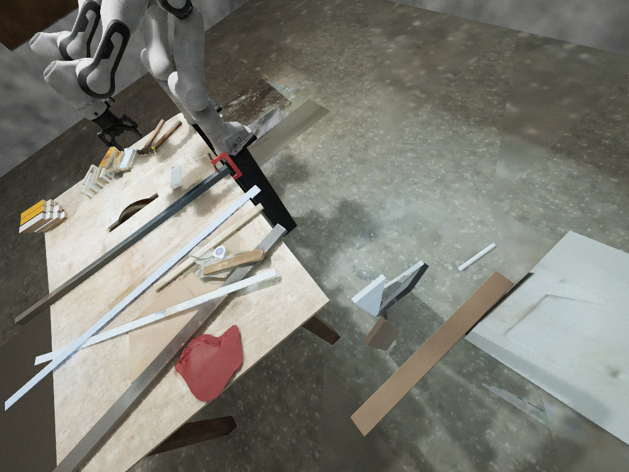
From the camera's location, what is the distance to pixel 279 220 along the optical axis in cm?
202.7

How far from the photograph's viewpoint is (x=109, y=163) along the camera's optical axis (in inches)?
62.99

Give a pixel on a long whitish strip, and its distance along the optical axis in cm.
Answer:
(96, 339), 114.0 cm

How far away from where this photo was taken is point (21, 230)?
153.2 centimetres

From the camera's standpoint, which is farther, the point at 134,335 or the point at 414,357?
the point at 134,335

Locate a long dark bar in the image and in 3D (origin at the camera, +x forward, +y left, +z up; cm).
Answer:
(163, 216), at (134.8, 73.1, 9.3)

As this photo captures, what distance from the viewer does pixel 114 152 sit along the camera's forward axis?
1.632m

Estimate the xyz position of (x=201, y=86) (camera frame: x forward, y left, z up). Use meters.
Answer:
(1.146, 0.463, 0.612)

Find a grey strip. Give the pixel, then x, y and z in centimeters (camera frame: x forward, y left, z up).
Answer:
[77, 461], at (91.4, 77.7, -73.7)

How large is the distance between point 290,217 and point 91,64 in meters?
1.364

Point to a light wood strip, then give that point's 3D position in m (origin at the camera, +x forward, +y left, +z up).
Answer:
[239, 223], at (1.212, 0.324, 0.055)

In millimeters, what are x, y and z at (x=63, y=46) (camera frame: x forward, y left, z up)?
(1121, 1007, 761)

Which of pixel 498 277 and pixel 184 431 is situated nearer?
pixel 498 277

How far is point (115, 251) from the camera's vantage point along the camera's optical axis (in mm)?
1321

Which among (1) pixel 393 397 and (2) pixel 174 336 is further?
(2) pixel 174 336

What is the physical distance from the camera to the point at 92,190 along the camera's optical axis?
5.290 ft

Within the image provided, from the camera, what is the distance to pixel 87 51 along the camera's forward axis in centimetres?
117.1

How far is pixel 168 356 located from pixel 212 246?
443 mm

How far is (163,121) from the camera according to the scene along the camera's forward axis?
1.784 m

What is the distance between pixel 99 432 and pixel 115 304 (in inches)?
18.55

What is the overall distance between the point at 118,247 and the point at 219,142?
2.281ft

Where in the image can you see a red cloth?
[209,379]
